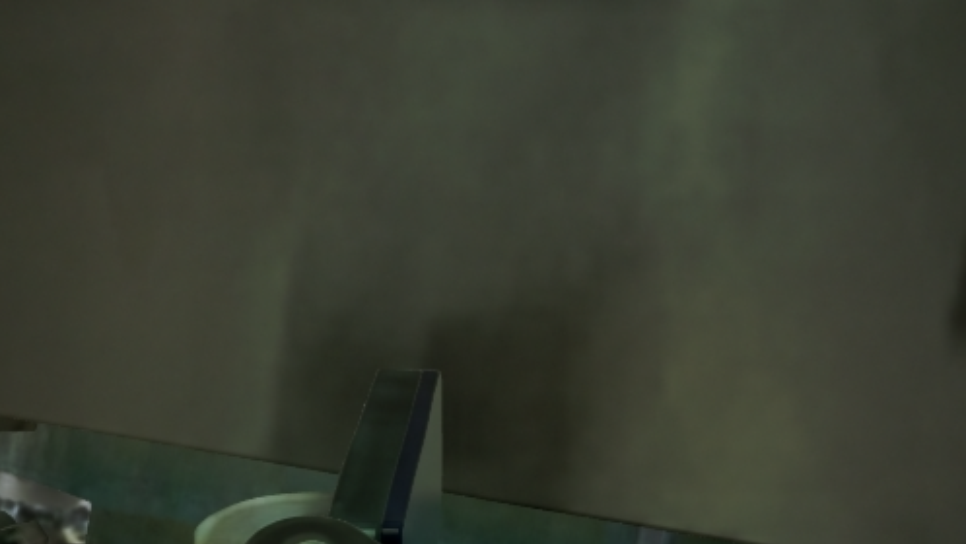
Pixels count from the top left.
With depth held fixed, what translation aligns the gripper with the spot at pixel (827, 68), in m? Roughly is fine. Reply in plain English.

Move 0.01 m to the right and 0.04 m up to align with the spot at pixel (827, 68).

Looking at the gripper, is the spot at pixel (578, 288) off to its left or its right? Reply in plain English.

It's left for the spot at pixel (578, 288).

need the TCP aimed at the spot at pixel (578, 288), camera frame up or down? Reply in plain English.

Looks like up.

